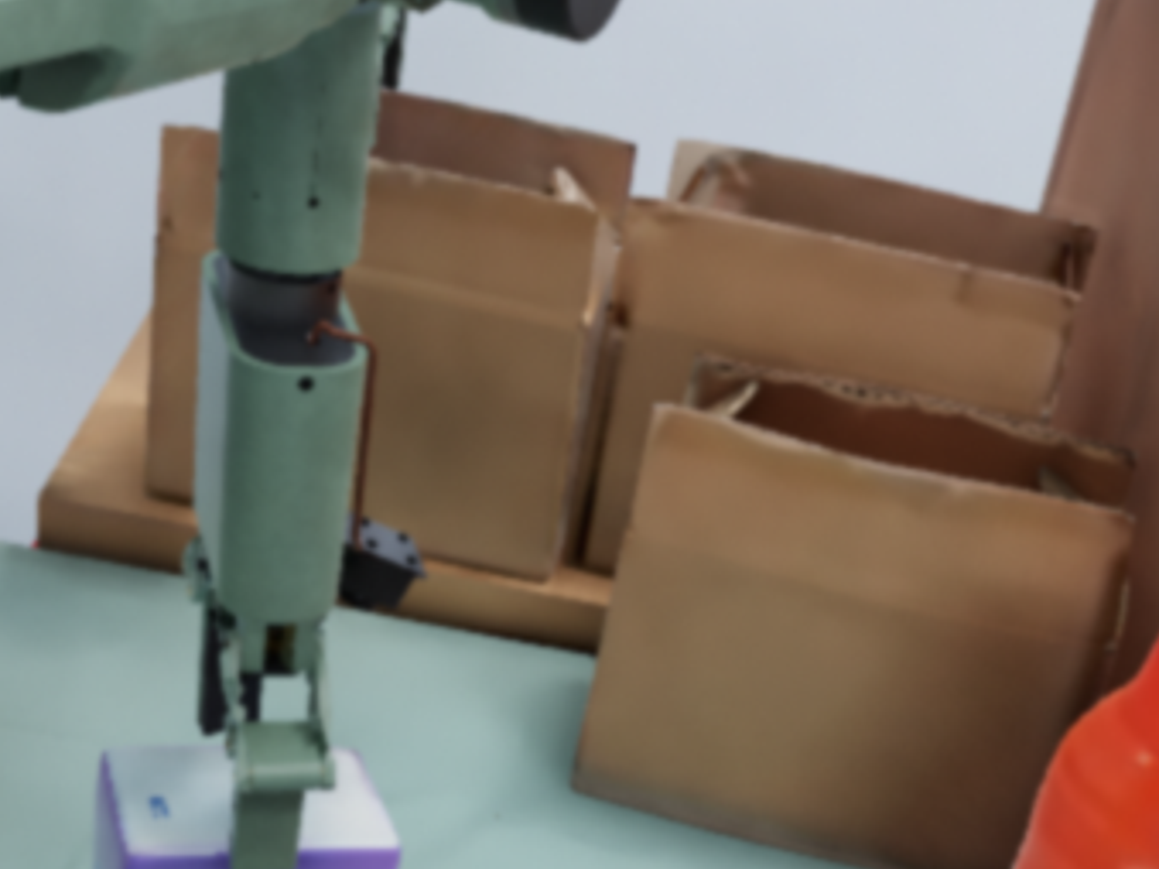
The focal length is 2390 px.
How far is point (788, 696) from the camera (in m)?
1.075
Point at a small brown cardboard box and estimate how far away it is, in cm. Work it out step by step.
Location: (907, 627)
Edges: (615, 567), (1107, 681)
Span in pixels = √((1107 − 615)² + (681 − 567)²) = 505 px
Real span ≈ 21.9 cm
Distance from the camera = focal length × real span / span in pixels = 2390 × 21.9 / 505 = 103.6 cm
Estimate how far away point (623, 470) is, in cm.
121.0
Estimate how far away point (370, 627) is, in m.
1.228
